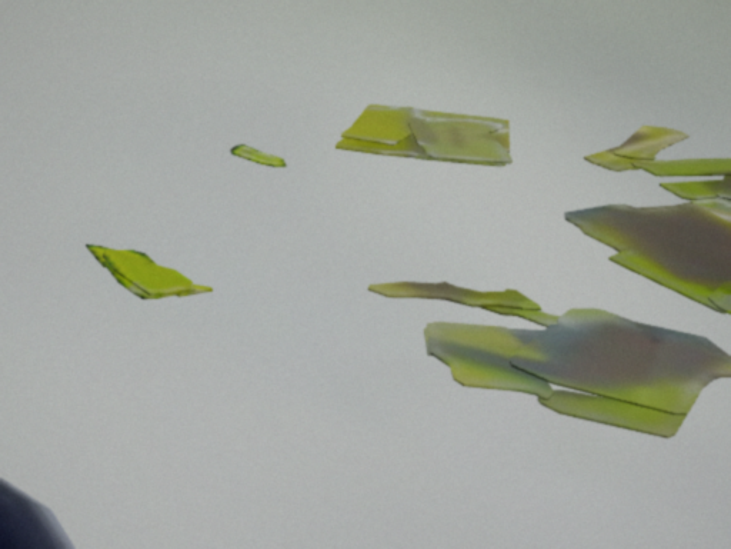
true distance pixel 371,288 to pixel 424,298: 0.011 m
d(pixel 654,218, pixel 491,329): 0.084 m
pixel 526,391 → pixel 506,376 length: 0.006 m
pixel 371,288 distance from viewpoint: 0.424 m
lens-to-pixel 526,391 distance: 0.389 m
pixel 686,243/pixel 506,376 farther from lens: pixel 686,243
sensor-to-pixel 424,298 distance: 0.424 m
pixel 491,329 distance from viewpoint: 0.410 m
